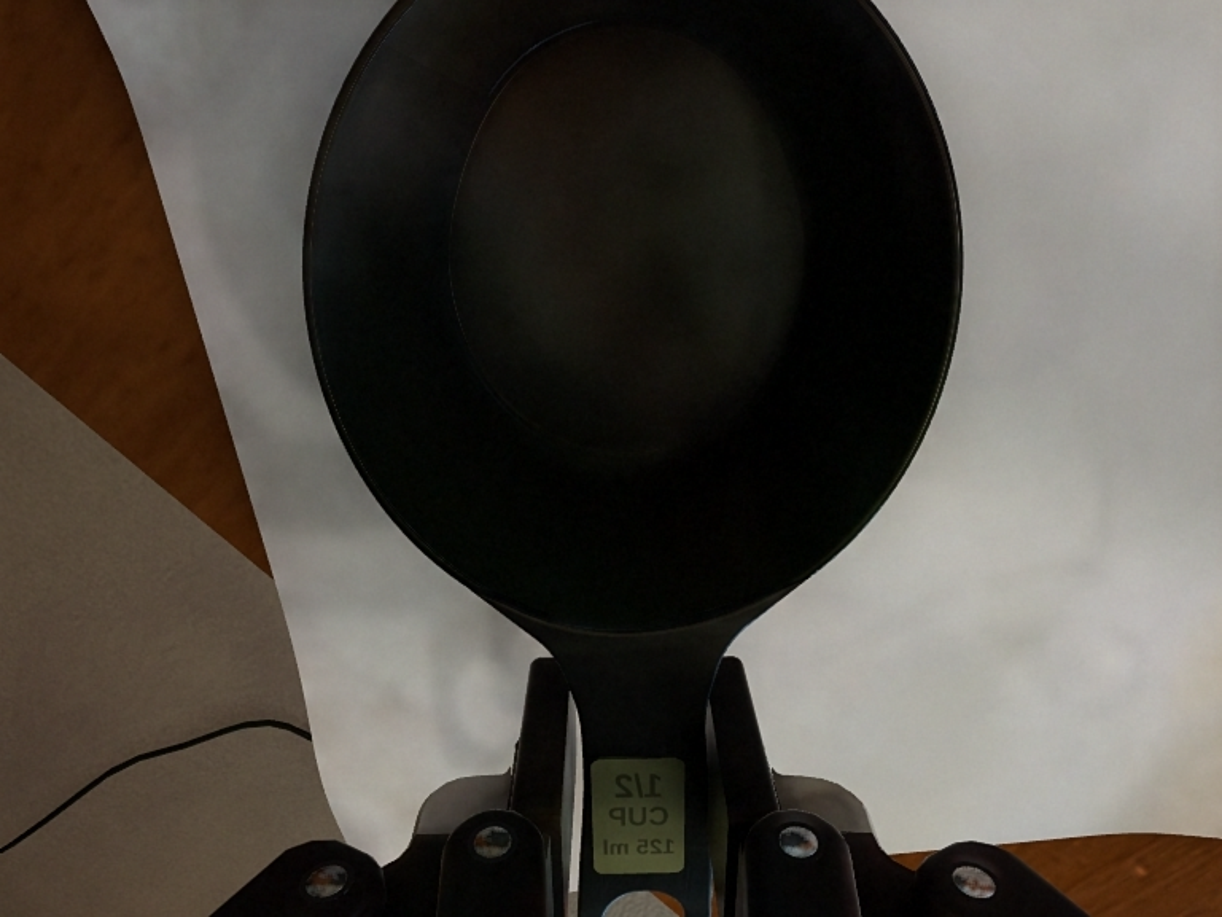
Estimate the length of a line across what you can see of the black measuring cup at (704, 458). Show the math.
Physical size ≈ 7.4 cm
Opposite edges: (350, 458), (913, 458)
Size in pixels = 913 − 350 = 563 px
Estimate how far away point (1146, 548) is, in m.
0.199
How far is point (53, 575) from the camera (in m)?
1.106
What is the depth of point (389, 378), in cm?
13.3
